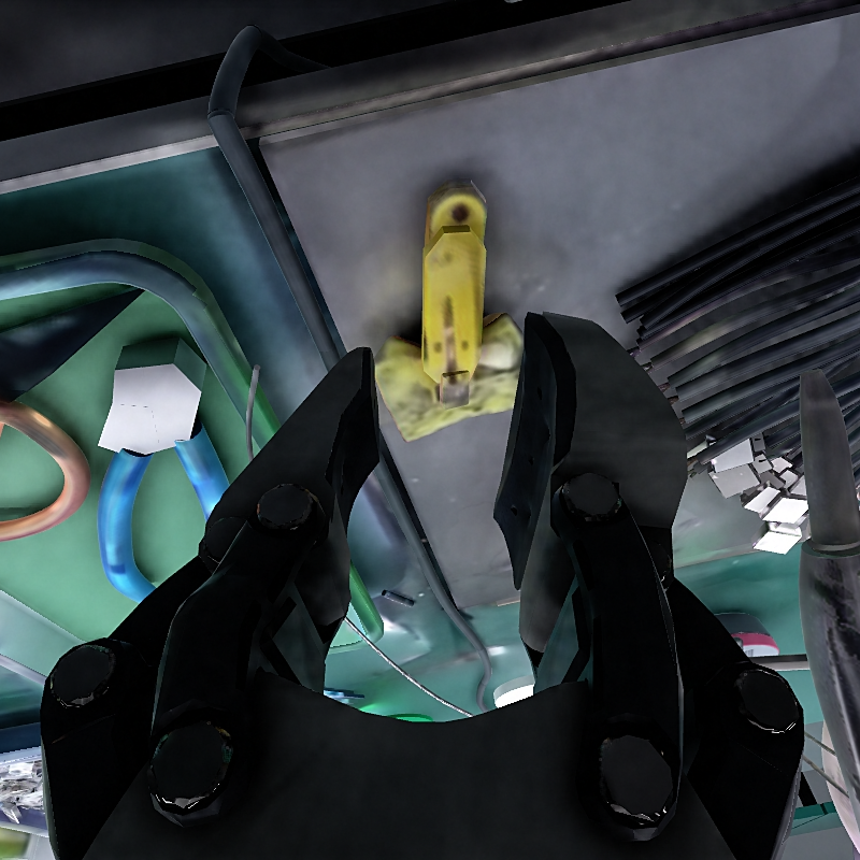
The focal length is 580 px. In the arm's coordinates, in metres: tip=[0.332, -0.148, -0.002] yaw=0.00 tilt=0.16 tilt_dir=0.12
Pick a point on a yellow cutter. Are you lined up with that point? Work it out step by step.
Yellow cutter: at (460, 331)
Where the gripper would land: (430, 300)
Gap right in the picture ≈ 0.008 m
Gap up in the picture ≈ -0.010 m
Picture right, in the arm's axes = (cos(yaw), sin(yaw)) = (cos(0.00), sin(0.00)) = (1.000, 0.000)
Picture up, in the arm's axes = (-sin(yaw), cos(yaw)) = (0.000, 1.000)
Move = gap right · picture right + gap up · picture up = 0.008 · (1.000, 0.000) + (-0.010) · (0.000, 1.000) = (0.008, -0.010) m
Goal = tip + move = (0.332, -0.148) + (0.008, -0.010) = (0.340, -0.158) m
Distance to move = √(0.008² + (-0.010)²) = 0.013 m
Lined up (within 0.02 m)? 0.013 < 0.02, so yes
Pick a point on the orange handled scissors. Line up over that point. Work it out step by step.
Orange handled scissors: at (4, 361)
Where the gripper would land: (430, 300)
Gap right in the picture ≈ -0.112 m
Gap up in the picture ≈ -0.016 m
Picture right, in the arm's axes = (cos(yaw), sin(yaw)) = (cos(0.00), sin(0.00)) = (1.000, 0.000)
Picture up, in the arm's axes = (-sin(yaw), cos(yaw)) = (0.000, 1.000)
Move = gap right · picture right + gap up · picture up = -0.112 · (1.000, 0.000) + (-0.016) · (0.000, 1.000) = (-0.112, -0.016) m
Goal = tip + move = (0.332, -0.148) + (-0.112, -0.016) = (0.220, -0.164) m
Distance to move = √((-0.112)² + (-0.016)²) = 0.113 m
Already lined up (within 0.02 m)? 0.113 ≥ 0.02, so no
